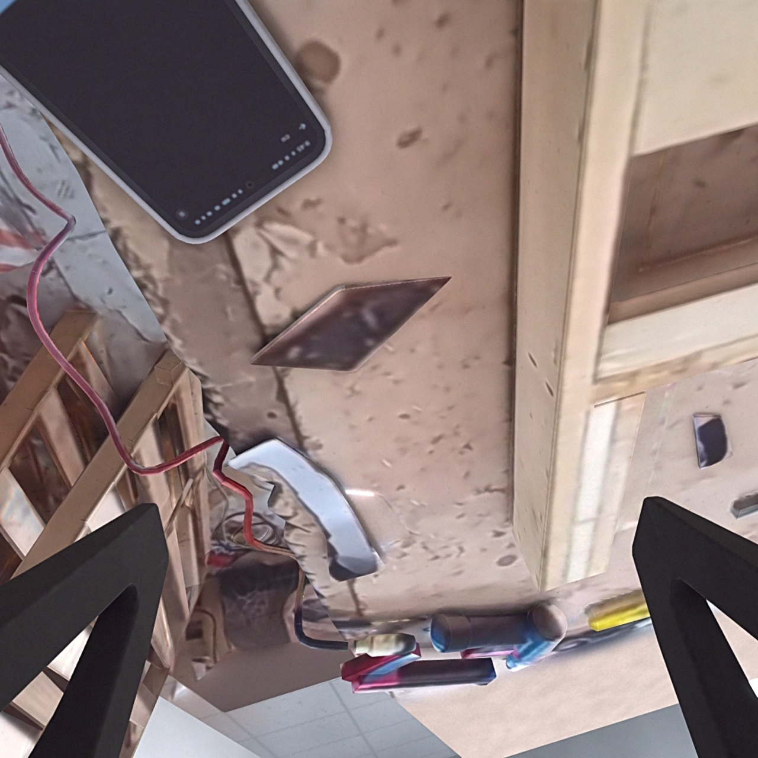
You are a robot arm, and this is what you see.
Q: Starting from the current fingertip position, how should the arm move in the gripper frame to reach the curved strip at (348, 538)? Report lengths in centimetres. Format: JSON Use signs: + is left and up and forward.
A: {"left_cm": 2.7, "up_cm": -26.2, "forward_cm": 28.0}
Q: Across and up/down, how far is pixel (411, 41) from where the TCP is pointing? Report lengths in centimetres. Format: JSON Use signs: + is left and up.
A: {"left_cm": -1.0, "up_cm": 8.3}
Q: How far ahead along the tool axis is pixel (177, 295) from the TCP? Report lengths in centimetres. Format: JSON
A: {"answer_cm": 20.1}
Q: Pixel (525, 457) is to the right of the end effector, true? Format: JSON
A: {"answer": true}
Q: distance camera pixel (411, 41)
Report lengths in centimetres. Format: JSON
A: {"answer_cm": 24.0}
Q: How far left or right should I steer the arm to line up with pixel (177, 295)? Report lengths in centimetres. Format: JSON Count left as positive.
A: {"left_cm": 10.4}
